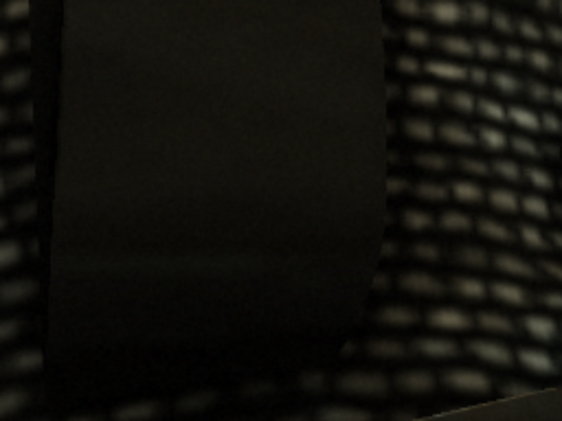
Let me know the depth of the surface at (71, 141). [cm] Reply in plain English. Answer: It's 9.6 cm away.
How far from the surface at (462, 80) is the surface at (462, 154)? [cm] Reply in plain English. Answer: It comes to 0.5 cm.
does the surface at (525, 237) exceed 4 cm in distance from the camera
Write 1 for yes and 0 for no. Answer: 1
